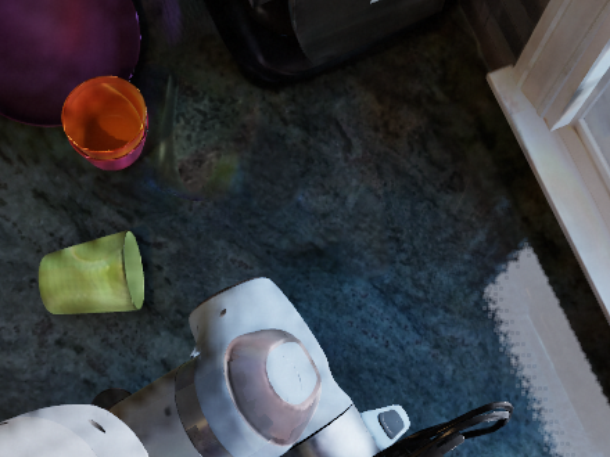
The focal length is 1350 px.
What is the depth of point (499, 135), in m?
1.413
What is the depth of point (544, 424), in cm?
131.9
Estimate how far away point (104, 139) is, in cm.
134.4
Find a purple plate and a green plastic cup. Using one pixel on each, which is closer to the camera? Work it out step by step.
Purple plate: at (29, 38), depth ≈ 140.5 cm
Green plastic cup: at (104, 272), depth ≈ 126.2 cm
Depths: 126.2 < 140.5
Closer to the camera: green plastic cup
